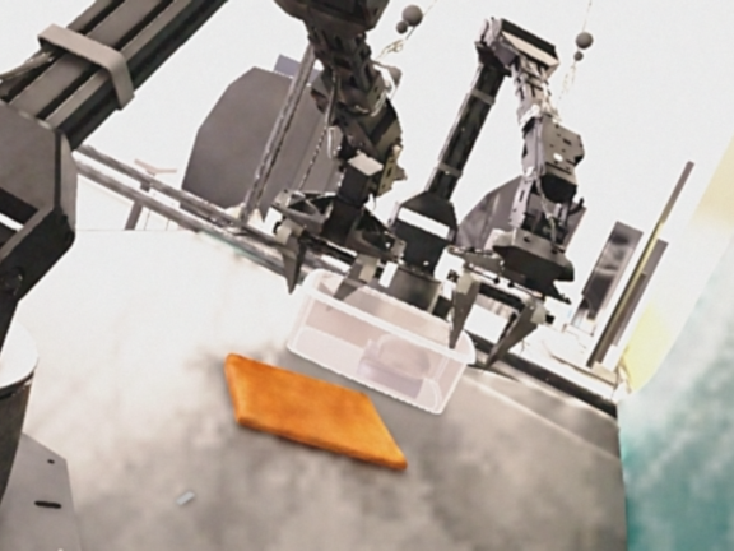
What's the distance from my viewpoint to the clear plastic container at x=413, y=353 in millimetres? Don't use digits. eight hundred sixty-two millimetres
What's the distance from my viewpoint to the orange towel at x=306, y=418 in millimetres? Don't use digits. six hundred eighty-four millimetres
What's the distance from my viewpoint to the monitor at x=590, y=370 in millimetres? Don't use digits. one thousand five hundred seventy-four millimetres
What's the distance from my viewpoint to the spot at pixel x=478, y=466 in millimetres? Don't use digits. seven hundred eighty millimetres
